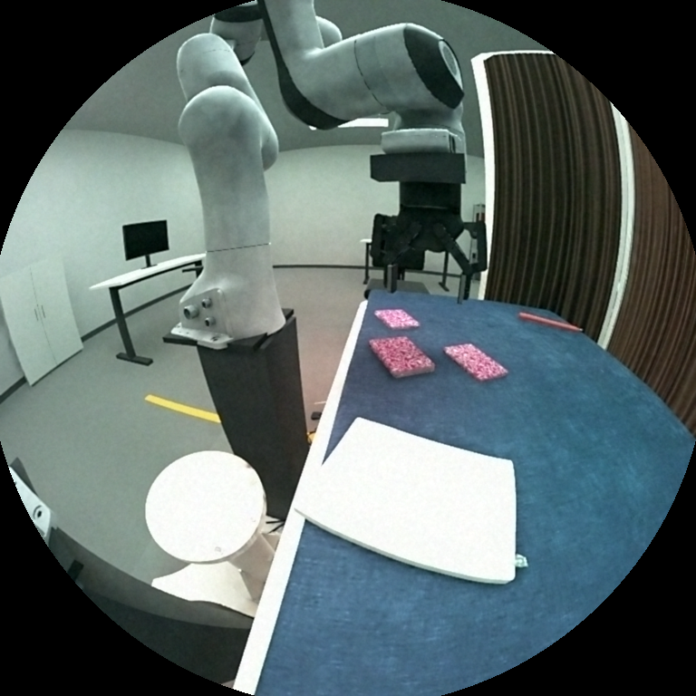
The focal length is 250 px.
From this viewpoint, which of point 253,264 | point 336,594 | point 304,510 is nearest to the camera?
point 336,594

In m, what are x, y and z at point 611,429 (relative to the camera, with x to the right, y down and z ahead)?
(0.321, 0.099, 0.167)

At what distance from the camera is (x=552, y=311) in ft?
2.017

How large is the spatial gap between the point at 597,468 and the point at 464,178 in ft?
0.983

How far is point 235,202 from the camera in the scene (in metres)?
0.278

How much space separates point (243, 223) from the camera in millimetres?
299

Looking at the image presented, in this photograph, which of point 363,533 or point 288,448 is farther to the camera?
point 288,448

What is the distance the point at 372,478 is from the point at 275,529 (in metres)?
0.685

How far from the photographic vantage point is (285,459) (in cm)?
46.8

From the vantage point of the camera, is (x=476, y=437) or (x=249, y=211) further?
(x=249, y=211)

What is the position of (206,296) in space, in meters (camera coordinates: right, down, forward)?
(-0.219, -0.079, 0.334)

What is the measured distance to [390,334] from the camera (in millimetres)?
396

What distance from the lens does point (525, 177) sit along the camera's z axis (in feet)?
1.711

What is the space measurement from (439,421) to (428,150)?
0.252 m

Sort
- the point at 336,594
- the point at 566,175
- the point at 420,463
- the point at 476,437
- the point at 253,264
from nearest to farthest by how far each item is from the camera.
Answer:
1. the point at 336,594
2. the point at 420,463
3. the point at 476,437
4. the point at 253,264
5. the point at 566,175

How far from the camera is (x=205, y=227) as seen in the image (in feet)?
0.985

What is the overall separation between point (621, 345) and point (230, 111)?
102.9cm

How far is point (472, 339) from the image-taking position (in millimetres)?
388

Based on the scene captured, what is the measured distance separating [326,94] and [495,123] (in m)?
0.865

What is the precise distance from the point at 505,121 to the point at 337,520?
108.5 cm

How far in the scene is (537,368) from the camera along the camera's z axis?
0.985 ft

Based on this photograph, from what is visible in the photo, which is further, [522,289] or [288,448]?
[522,289]

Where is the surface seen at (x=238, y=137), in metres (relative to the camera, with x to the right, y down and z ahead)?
(-0.136, -0.263, 0.209)
